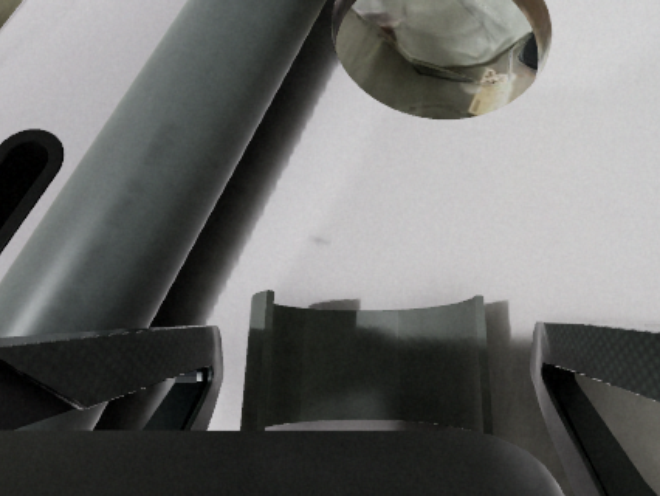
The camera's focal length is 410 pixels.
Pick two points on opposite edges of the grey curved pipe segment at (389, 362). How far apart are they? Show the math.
True span ≈ 5.1 cm
Edges: (246, 360), (487, 364)
Span in the image = √((487 − 246)² + (364 − 360)²) = 241 px
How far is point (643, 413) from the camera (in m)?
0.114
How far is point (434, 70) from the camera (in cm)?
44.7
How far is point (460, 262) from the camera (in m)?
0.125
